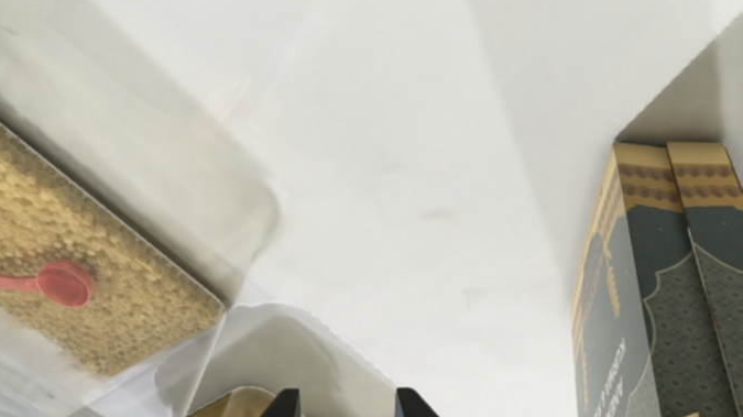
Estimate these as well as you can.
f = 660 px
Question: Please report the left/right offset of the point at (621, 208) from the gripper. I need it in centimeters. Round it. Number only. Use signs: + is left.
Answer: -11

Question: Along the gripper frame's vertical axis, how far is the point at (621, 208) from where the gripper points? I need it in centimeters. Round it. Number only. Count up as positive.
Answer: -3

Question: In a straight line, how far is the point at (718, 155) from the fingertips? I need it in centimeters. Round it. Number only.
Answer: 24

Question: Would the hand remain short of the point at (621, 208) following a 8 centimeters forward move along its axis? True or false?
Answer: true

